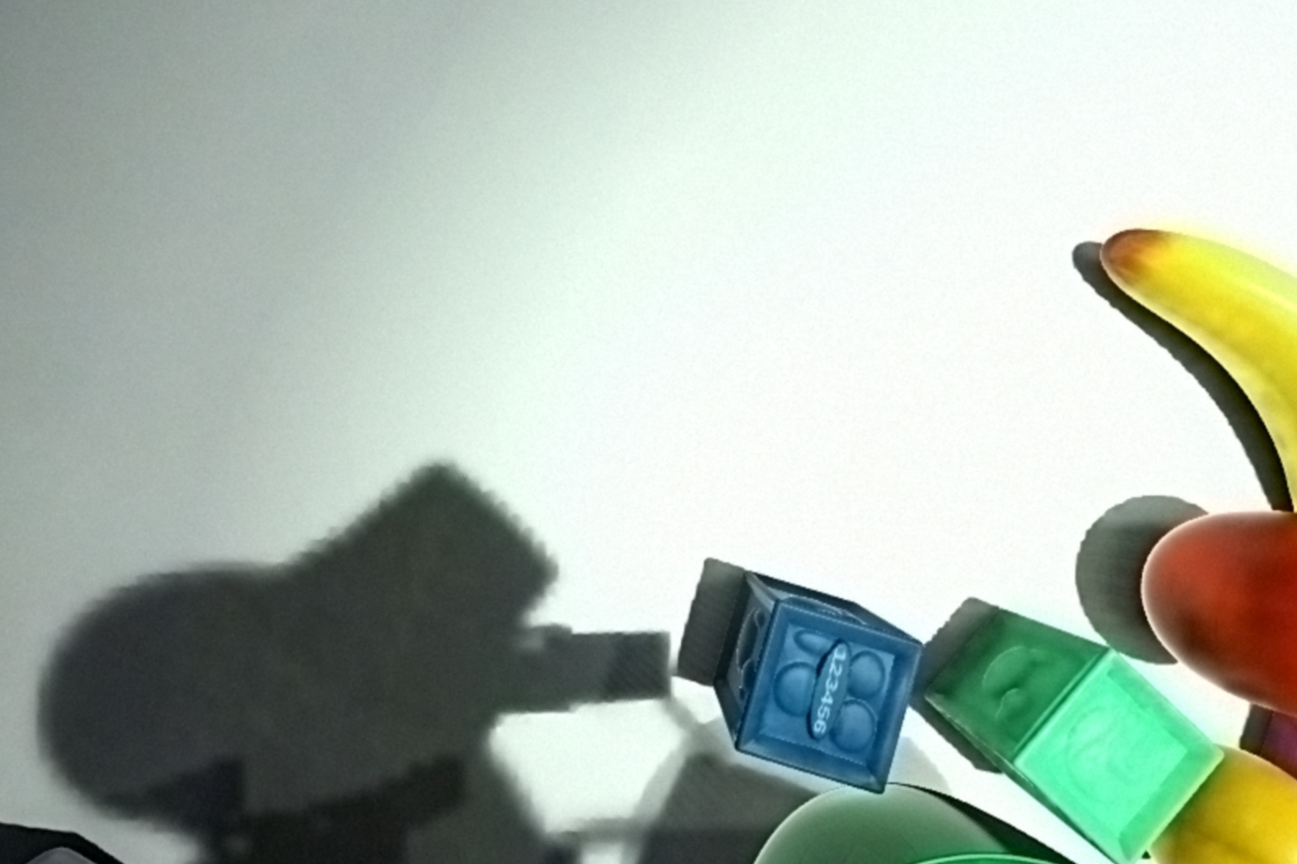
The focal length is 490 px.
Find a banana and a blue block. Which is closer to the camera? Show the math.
Banana: at (1291, 335), depth ≈ 19.5 cm
Blue block: at (804, 672), depth ≈ 17.1 cm
Depths: 17.1 < 19.5
Answer: blue block
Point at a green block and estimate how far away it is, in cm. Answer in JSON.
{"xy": [1118, 742], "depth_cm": 17.1}
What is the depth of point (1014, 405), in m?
0.229
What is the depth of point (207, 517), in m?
0.222
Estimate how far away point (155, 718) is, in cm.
21.7
